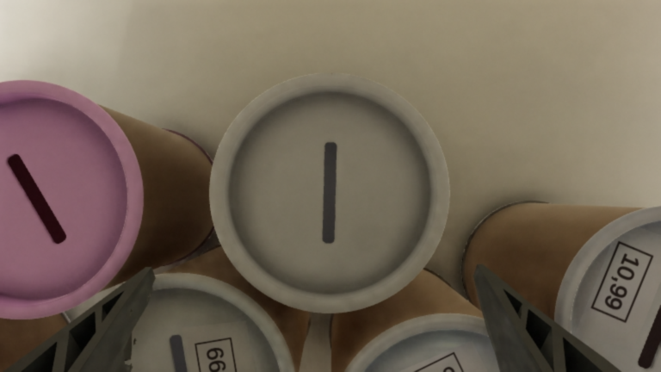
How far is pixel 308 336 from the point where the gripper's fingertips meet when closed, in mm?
138

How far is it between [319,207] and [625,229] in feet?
0.300

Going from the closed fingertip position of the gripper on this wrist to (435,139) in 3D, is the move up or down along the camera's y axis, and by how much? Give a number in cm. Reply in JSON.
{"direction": "up", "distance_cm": 3.6}

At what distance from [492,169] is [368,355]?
145mm

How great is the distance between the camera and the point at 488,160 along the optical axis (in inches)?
9.67

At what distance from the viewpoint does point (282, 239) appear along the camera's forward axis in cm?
14.7

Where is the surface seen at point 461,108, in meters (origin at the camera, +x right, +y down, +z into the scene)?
(0.069, -0.041, 0.246)

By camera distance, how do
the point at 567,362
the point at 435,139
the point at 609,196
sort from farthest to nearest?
the point at 609,196 → the point at 435,139 → the point at 567,362

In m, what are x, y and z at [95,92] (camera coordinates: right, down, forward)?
(-0.125, -0.050, 0.247)

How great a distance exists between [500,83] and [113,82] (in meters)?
0.205

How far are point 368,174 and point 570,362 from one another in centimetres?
7.5

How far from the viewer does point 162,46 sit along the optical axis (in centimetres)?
24.8

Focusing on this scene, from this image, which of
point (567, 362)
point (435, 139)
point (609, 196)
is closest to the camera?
point (567, 362)

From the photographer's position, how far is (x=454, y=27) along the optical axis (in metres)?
0.247

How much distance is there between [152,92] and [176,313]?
14.2cm

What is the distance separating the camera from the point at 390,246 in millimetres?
146

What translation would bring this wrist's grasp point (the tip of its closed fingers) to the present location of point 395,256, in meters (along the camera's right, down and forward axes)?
(0.024, 0.000, 0.027)

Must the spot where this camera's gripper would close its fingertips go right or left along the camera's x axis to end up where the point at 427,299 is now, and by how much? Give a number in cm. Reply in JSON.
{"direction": "right", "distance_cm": 3.8}

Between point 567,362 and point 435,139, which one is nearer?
point 567,362

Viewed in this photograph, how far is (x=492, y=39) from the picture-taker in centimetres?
24.7

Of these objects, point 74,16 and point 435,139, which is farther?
point 74,16

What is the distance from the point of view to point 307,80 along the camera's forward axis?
0.140 meters

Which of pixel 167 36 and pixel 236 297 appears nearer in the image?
pixel 236 297

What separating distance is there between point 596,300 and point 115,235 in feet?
0.499

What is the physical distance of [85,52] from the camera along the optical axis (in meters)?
0.248

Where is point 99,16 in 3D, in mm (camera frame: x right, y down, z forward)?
(-123, -90, 248)

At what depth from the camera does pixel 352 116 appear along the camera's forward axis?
147 mm
